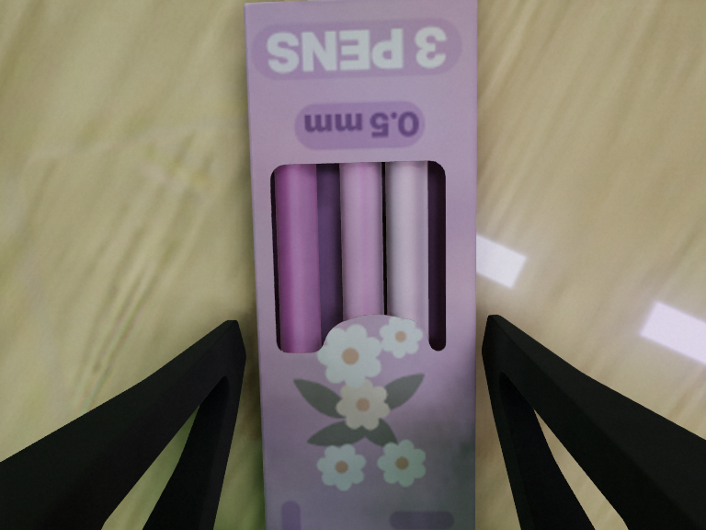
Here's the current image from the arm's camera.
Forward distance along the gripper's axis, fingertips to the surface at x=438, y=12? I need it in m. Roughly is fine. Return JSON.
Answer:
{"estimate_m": 0.03}
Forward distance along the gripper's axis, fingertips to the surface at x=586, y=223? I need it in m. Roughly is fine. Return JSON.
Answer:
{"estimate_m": 0.02}
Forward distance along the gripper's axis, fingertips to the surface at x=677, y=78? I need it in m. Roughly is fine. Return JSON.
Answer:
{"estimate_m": 0.04}
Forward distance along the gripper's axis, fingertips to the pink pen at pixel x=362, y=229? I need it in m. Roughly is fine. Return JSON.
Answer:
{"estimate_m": 0.01}
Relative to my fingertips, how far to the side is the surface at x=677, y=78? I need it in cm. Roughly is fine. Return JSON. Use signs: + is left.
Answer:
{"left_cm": -9}
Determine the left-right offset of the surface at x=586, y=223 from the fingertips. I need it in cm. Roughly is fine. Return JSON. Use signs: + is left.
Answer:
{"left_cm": -6}
